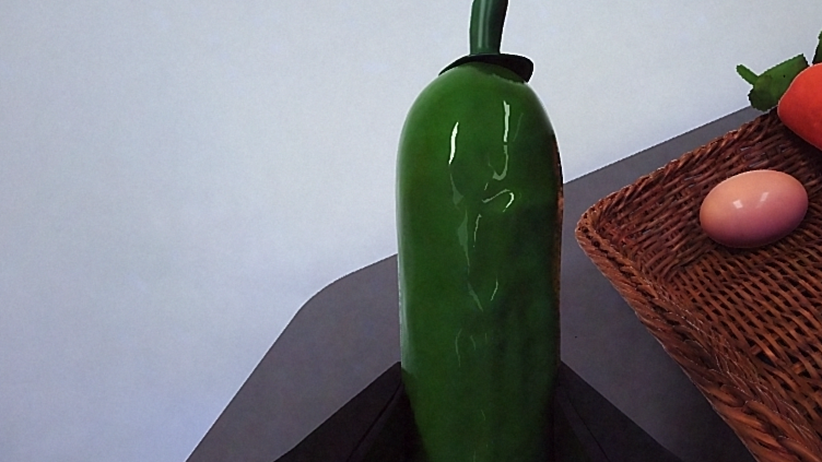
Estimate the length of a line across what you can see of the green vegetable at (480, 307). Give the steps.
Actual size: about 2.8 cm
Edges: (399, 307), (559, 307)
Size in the image = 559 - 399 = 160 px
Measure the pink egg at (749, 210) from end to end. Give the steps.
Actual size: about 5.9 cm
Edges: (702, 226), (806, 191)
Size in the image = sqrt((806 - 702)^2 + (226 - 191)^2) = 110 px
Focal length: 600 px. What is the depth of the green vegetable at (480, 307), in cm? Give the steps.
Distance from the camera = focal length * actual size / size in the image = 600 * 2.8 / 160 = 10.5 cm
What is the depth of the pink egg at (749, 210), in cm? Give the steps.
Distance from the camera = focal length * actual size / size in the image = 600 * 5.9 / 110 = 32.2 cm
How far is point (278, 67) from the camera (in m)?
0.64
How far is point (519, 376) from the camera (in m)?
0.10
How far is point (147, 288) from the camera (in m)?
0.78
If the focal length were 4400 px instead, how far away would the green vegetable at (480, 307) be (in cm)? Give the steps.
Distance from the camera = focal length * actual size / size in the image = 4400 * 2.8 / 160 = 77.0 cm
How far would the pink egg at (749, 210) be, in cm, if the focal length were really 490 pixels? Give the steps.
Distance from the camera = focal length * actual size / size in the image = 490 * 5.9 / 110 = 26.3 cm
